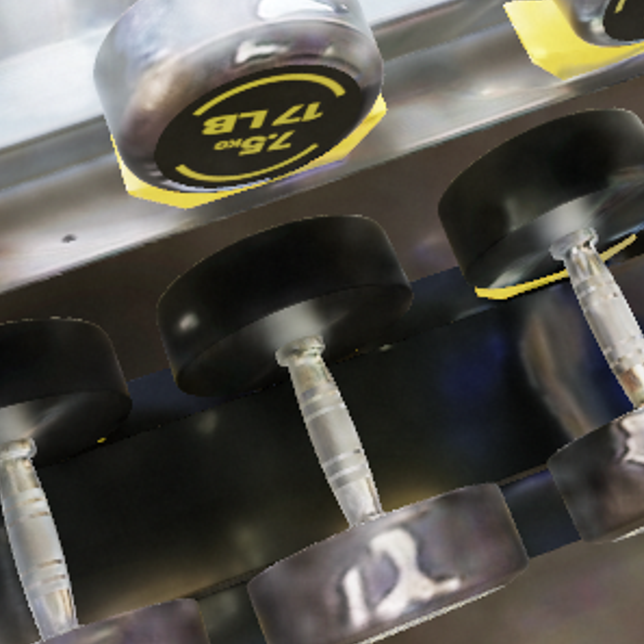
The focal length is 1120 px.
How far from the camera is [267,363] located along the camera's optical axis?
87.5 centimetres

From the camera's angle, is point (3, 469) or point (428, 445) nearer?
point (3, 469)

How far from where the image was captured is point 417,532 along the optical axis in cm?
72.6

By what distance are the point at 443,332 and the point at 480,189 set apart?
0.151 meters

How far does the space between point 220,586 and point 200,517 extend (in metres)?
0.056

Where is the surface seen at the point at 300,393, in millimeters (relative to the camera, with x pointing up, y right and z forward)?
(-53, -16, 842)

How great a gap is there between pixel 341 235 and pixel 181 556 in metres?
0.296

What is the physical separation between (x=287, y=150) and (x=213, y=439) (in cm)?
40.7

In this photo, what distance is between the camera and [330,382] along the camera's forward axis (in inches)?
33.18

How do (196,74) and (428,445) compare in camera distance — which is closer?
(196,74)

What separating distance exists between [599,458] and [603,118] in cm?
25.1

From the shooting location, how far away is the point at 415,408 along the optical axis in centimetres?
93.9

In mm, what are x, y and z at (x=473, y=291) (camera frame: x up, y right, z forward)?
(27, 135, 996)

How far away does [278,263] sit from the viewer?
78.0cm

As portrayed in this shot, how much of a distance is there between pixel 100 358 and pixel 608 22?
440mm

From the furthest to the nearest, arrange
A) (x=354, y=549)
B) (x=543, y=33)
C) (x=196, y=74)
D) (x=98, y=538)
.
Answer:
(x=98, y=538)
(x=354, y=549)
(x=543, y=33)
(x=196, y=74)

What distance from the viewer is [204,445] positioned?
3.046 feet

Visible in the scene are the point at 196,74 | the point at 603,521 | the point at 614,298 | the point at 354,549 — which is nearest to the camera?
the point at 196,74

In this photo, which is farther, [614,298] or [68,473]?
[68,473]

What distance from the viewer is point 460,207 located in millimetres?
858

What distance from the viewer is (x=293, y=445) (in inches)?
36.70

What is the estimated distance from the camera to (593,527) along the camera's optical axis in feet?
2.617

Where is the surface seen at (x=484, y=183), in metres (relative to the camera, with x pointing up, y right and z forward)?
(0.104, 0.122, 0.836)
